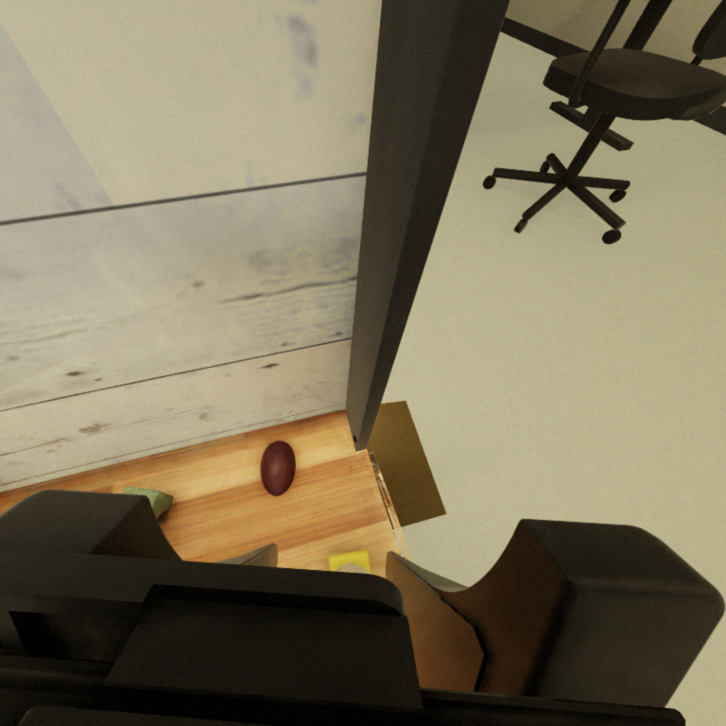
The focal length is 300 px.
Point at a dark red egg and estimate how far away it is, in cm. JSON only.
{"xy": [274, 453], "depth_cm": 27.3}
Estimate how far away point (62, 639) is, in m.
0.04
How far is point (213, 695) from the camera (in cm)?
2.7
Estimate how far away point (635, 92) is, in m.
0.94
